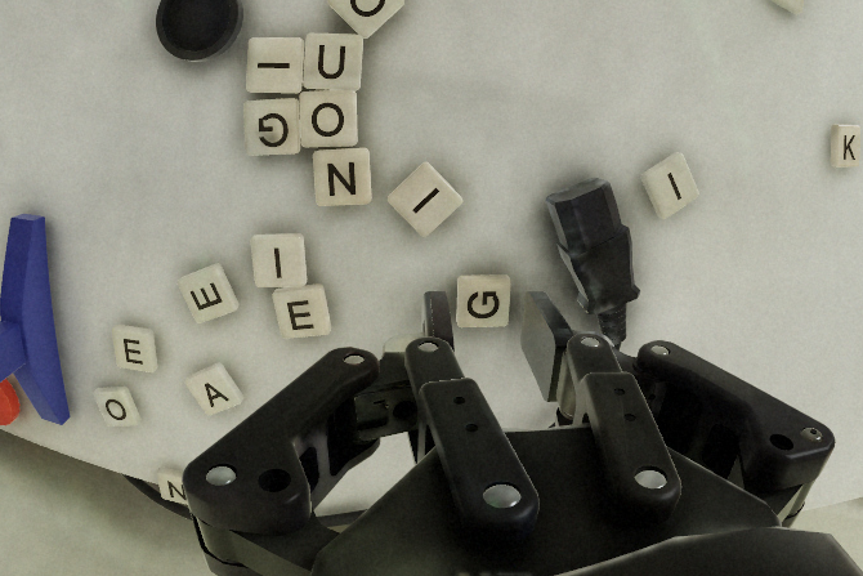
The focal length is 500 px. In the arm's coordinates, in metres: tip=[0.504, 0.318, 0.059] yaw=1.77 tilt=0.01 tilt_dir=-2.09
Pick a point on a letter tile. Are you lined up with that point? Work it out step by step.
Letter tile: pixel (209, 391)
Spot straight below the gripper: (479, 314)
Error right in the picture ≈ -0.105 m
Error up in the picture ≈ -0.036 m
Picture right, in the arm's axes = (cos(yaw), sin(yaw)) = (cos(1.77), sin(1.77)) = (-0.198, 0.980)
Picture up, in the arm's axes = (-sin(yaw), cos(yaw)) = (-0.980, -0.198)
Move = error right × picture right + error up × picture up = -0.105 × (-0.198, 0.980) + (-0.036) × (-0.980, -0.198) = (0.056, -0.096) m
Goal = tip + move = (0.504, 0.318) + (0.056, -0.096) = (0.560, 0.222) m
Distance to move = √(0.056² + (-0.096)²) = 0.111 m
Lined up (within 0.02 m)? 0.111 ≥ 0.02, so no
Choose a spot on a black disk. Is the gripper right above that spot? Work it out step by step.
Black disk: pixel (188, 34)
Spot straight below the gripper: (479, 314)
Error right in the picture ≈ -0.101 m
Error up in the picture ≈ 0.101 m
Picture right, in the arm's axes = (cos(yaw), sin(yaw)) = (cos(1.77), sin(1.77)) = (-0.198, 0.980)
Picture up, in the arm's axes = (-sin(yaw), cos(yaw)) = (-0.980, -0.198)
Move = error right × picture right + error up × picture up = -0.101 × (-0.198, 0.980) + 0.101 × (-0.980, -0.198) = (-0.079, -0.119) m
Goal = tip + move = (0.504, 0.318) + (-0.079, -0.119) = (0.425, 0.199) m
Distance to move = √((-0.079)² + (-0.119)²) = 0.143 m
Lined up (within 0.02 m)? 0.143 ≥ 0.02, so no
